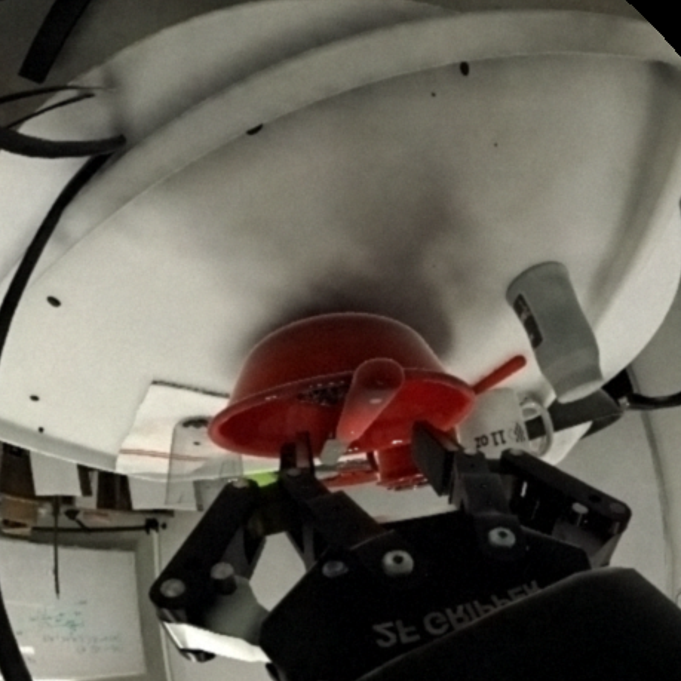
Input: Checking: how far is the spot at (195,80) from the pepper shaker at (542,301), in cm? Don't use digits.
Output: eighteen centimetres
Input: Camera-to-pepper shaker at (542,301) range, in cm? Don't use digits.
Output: sixteen centimetres
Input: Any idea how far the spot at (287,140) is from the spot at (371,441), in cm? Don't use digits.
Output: twenty-three centimetres
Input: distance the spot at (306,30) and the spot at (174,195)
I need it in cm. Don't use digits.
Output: seven centimetres
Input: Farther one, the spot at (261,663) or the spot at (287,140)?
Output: the spot at (261,663)
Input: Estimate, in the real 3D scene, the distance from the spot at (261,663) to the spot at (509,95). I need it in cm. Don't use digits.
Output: one hundred sixty-nine centimetres
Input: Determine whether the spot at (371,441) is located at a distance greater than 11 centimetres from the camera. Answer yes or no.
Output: yes
